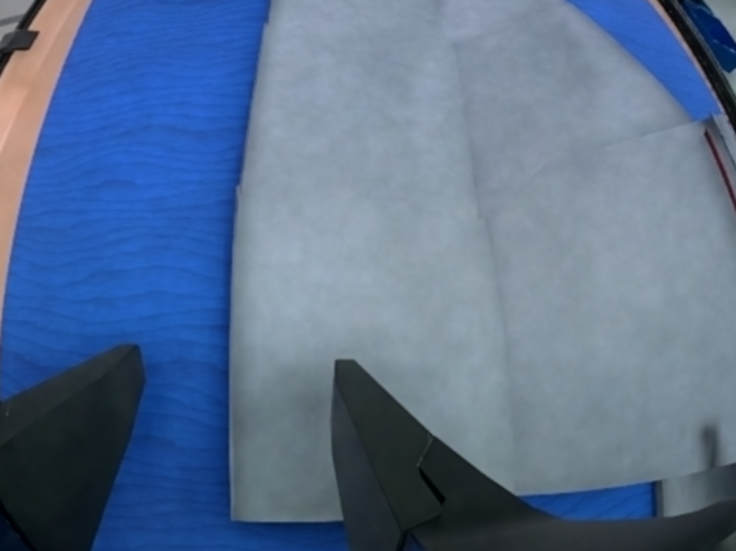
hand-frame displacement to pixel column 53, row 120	Left: 85 mm, up: 59 mm, forward: 71 mm.
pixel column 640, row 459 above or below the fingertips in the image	Below.
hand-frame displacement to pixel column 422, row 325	Right: 46 mm, up: 3 mm, forward: 17 mm.
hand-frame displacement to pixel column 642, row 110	Right: 120 mm, up: 65 mm, forward: 28 mm.
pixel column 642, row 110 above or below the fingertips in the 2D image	Above.
